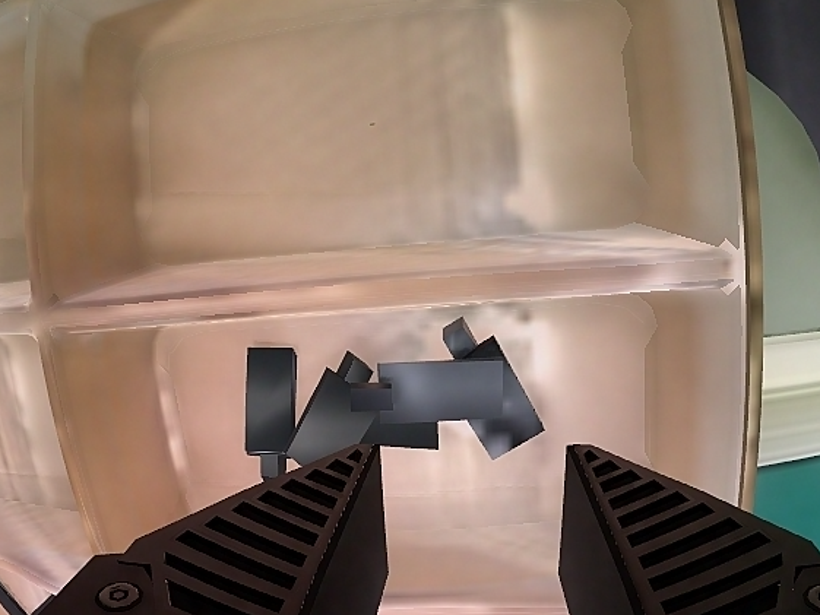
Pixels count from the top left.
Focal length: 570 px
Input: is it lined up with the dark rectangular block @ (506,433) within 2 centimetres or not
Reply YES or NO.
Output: YES
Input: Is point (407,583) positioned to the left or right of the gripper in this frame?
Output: I'm going with left.
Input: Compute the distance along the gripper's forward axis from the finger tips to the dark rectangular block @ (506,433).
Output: Around 5.0 centimetres to go.
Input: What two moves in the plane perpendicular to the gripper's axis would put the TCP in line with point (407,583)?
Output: Move the gripper 1.7 centimetres to the left and 3.8 centimetres down.
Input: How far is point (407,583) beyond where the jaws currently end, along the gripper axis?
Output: 2.9 centimetres in the pointing direction.
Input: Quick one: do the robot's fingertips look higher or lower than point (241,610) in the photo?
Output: In the photo, the robot's fingertips appear higher than point (241,610).
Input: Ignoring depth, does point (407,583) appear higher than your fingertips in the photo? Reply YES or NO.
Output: NO.
